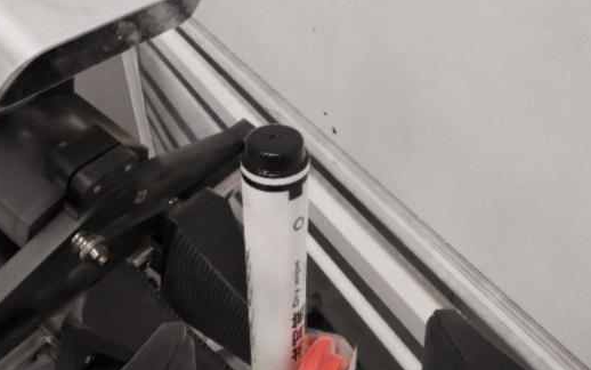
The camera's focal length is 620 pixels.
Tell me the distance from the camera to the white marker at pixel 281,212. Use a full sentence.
The estimated depth of the white marker at pixel 281,212 from the camera is 13.8 cm.

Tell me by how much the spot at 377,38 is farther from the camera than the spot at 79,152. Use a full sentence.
The spot at 377,38 is more remote from the camera than the spot at 79,152 by 10.5 cm.

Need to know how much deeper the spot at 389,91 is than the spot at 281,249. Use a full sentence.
In this image, the spot at 389,91 is behind the spot at 281,249 by roughly 14.3 cm.

